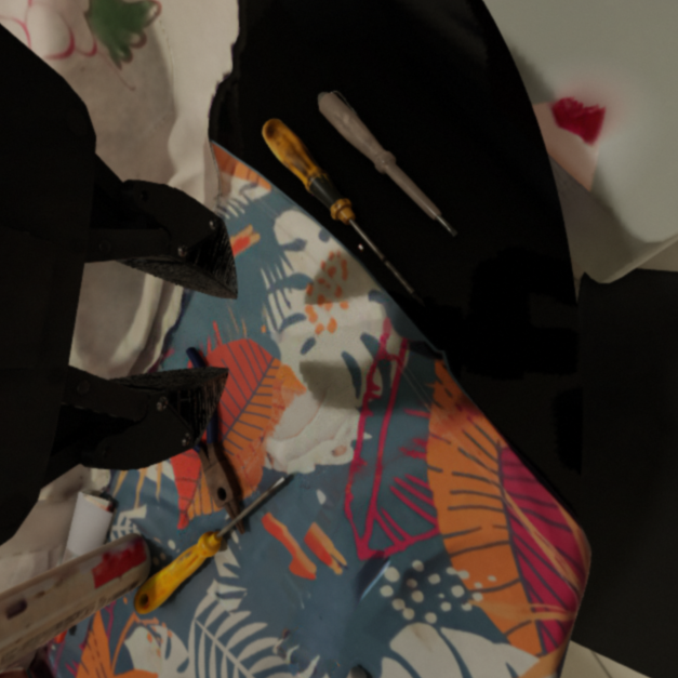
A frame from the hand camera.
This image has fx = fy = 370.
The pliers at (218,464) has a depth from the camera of 25.9 cm.
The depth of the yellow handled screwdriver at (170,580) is 26.7 cm.
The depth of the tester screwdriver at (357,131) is 21.5 cm.
